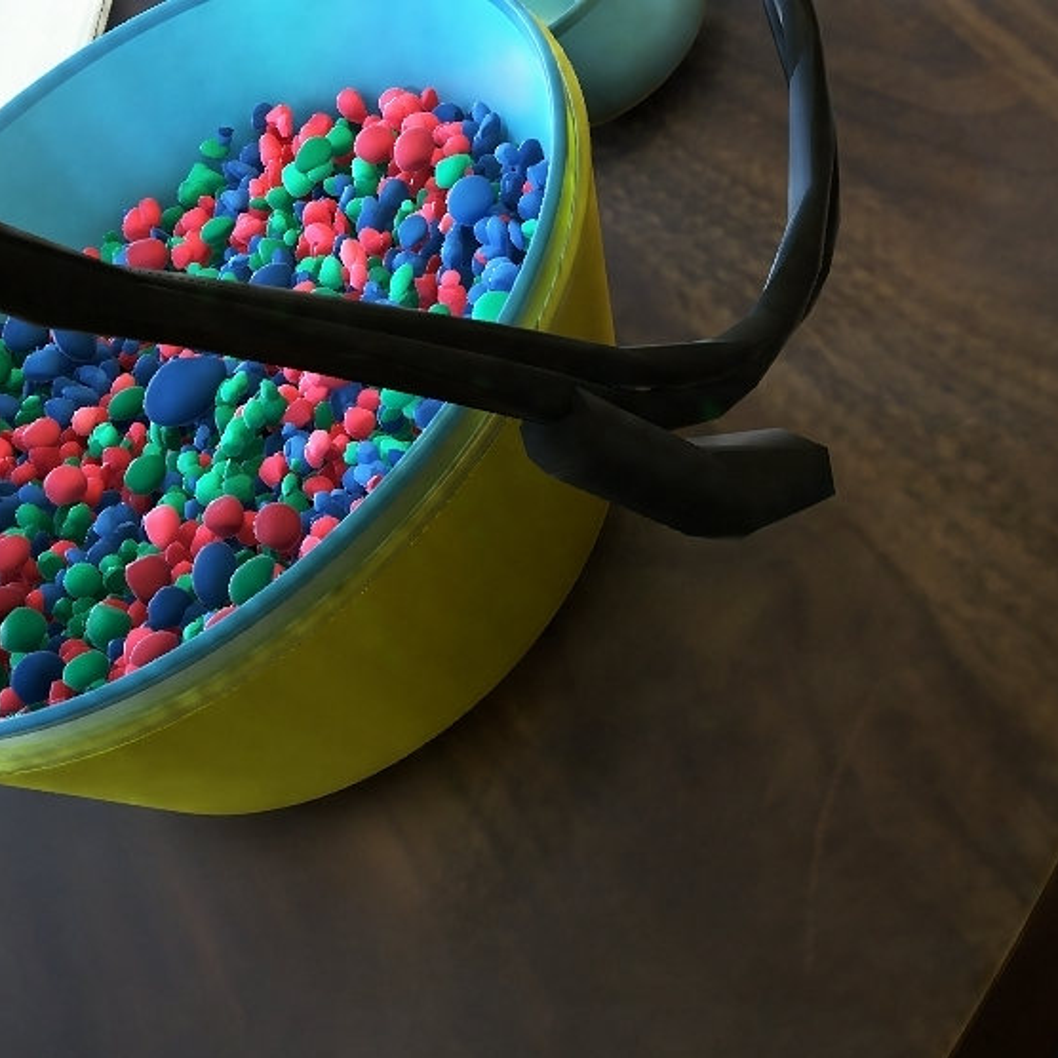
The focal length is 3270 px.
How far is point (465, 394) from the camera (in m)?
0.322
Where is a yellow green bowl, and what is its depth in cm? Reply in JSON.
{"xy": [480, 606], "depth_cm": 54.3}
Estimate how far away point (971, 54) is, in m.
0.613
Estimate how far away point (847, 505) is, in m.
0.560
